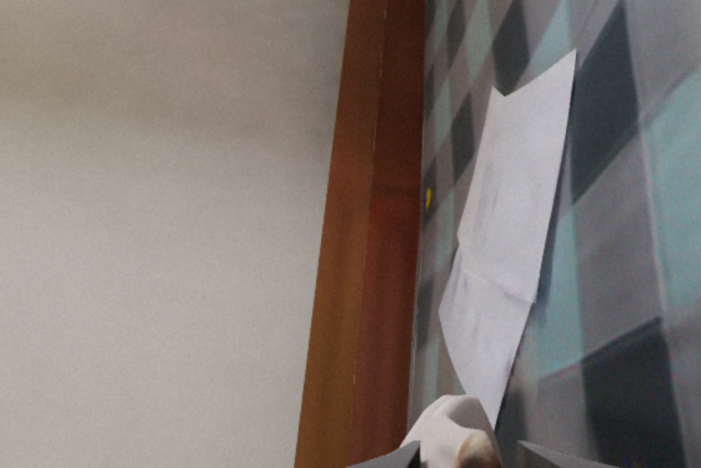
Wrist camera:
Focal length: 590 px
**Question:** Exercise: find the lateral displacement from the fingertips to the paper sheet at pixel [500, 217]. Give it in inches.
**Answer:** Right by 2.3 in.

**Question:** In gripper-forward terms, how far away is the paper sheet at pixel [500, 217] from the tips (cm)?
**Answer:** 41.3 cm.

